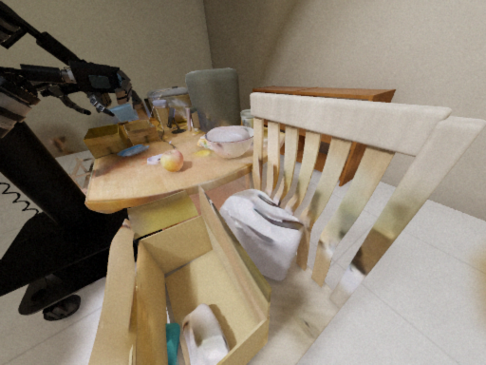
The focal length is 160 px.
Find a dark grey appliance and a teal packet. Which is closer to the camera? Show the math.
Dark grey appliance: pixel (211, 94), depth ≈ 75.1 cm
Teal packet: pixel (175, 339), depth ≈ 41.6 cm
Comparison: 41.6 < 75.1
Closer to the camera: teal packet
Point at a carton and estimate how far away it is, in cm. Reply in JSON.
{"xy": [127, 313], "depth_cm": 31.1}
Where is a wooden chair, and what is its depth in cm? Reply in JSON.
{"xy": [422, 126], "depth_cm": 19.7}
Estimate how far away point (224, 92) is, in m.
0.78
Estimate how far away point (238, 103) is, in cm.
85.3
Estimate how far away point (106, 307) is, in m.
0.31
